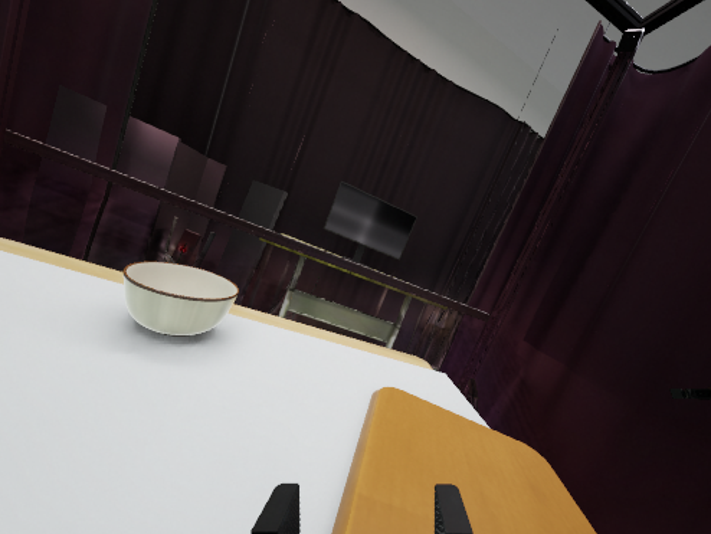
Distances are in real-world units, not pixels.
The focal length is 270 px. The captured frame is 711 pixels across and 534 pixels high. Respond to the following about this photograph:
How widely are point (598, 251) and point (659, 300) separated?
37.5 cm

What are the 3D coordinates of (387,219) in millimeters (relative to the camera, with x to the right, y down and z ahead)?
(262, -279, 1746)

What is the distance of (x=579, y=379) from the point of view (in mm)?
1000

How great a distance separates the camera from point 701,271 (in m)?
0.785

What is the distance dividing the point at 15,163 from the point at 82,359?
151.4cm

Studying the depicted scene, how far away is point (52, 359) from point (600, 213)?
1.938 metres

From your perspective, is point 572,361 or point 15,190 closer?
point 572,361

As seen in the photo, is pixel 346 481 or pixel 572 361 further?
pixel 572 361

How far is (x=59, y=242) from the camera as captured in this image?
138.0cm

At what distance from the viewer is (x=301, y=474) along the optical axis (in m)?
0.211

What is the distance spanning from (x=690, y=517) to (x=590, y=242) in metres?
1.148

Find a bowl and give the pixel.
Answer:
(153, 297)

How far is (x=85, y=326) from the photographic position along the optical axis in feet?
1.057

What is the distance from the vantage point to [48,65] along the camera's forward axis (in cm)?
127.2

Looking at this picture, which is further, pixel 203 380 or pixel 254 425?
pixel 203 380

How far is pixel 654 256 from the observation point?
0.929m

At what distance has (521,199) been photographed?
1.318 meters

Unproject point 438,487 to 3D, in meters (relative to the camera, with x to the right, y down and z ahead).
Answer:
(0.030, 0.076, 0.079)
